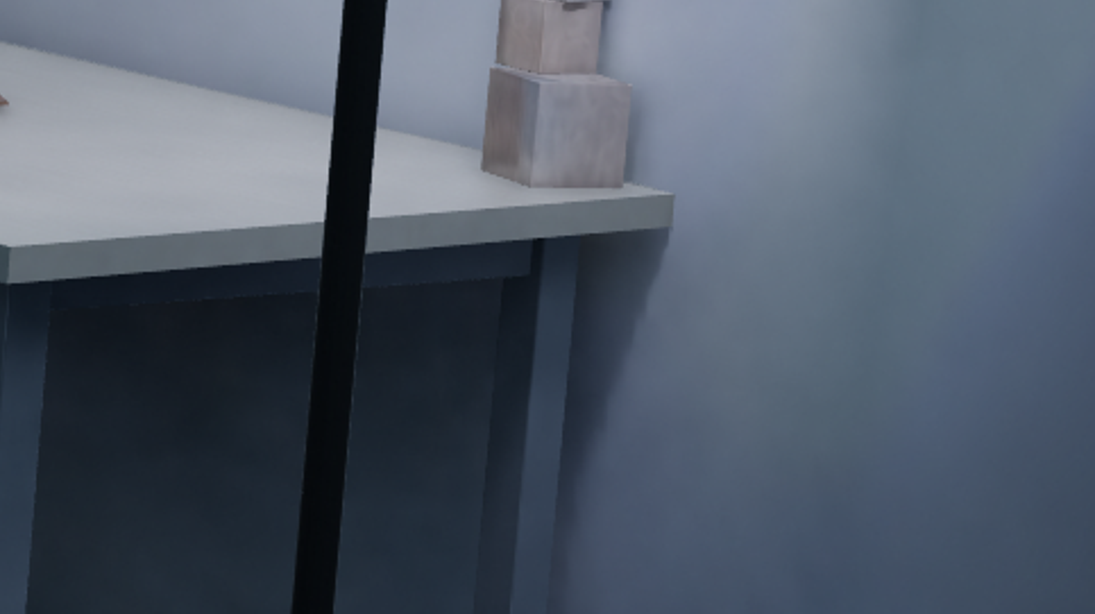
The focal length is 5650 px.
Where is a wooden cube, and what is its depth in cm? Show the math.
Pixel: (520, 118)
Edge pixels: (485, 123), (627, 135)
Size in the image = sqrt((627 - 485)**2 + (135 - 123)**2) = 143 px
Real size ~ 10.9 cm
Depth = focal length * real size / size in the image = 5650 * 10.9 / 143 = 430.7 cm
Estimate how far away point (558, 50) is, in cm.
423.9
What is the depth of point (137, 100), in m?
4.491
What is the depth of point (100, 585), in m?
4.700
